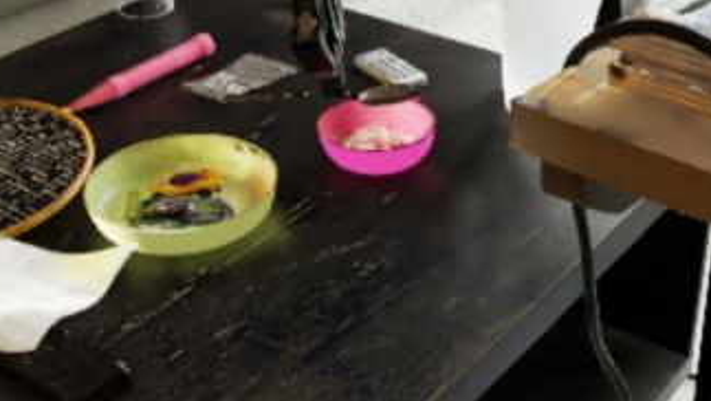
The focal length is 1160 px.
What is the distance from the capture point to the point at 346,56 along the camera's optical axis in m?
1.45

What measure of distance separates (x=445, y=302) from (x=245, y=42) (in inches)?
23.68

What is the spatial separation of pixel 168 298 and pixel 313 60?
24.8 cm

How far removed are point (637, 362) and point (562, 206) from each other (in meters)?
0.40

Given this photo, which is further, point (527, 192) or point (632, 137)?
point (527, 192)

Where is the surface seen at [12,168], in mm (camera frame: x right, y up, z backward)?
(-345, 32, -1224)

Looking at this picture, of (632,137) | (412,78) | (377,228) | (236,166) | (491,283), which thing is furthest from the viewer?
(412,78)

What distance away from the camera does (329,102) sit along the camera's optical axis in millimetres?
1344

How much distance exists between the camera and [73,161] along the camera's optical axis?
1252 mm

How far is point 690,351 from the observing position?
1.44 metres

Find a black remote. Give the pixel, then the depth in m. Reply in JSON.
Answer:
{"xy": [47, 375], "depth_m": 0.928}

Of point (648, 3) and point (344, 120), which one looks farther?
point (344, 120)

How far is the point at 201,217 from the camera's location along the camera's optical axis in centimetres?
110.8

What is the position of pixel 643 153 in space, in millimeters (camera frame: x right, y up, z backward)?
(150, 25, -592)

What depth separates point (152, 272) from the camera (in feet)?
3.52

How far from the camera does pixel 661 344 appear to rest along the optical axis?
1463mm

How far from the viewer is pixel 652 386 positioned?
4.598 ft

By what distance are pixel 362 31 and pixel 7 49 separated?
121.2cm

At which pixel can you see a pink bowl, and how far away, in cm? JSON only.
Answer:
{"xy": [344, 117], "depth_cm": 125.8}
